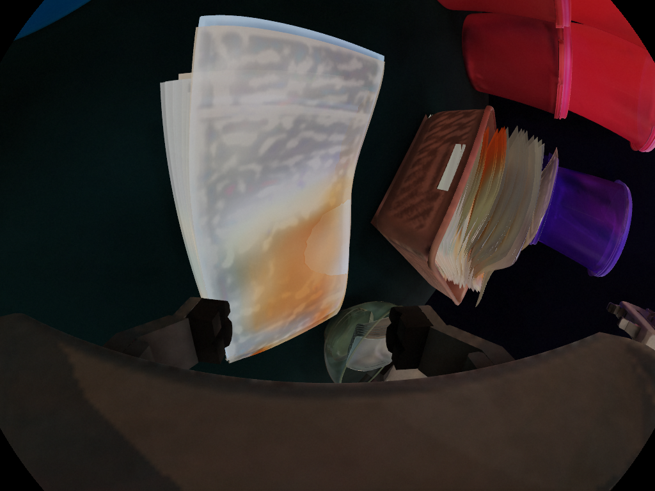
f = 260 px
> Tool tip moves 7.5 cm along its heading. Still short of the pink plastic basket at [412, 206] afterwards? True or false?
true
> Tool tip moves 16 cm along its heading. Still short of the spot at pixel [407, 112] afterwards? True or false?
true
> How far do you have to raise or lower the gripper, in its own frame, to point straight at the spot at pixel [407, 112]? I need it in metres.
up: 0.134 m
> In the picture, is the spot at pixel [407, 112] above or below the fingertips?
above
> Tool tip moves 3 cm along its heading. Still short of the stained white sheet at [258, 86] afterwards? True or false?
false
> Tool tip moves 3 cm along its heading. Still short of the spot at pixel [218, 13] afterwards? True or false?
true
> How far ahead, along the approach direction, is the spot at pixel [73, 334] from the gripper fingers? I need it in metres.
0.011 m
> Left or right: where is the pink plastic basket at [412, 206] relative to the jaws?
right
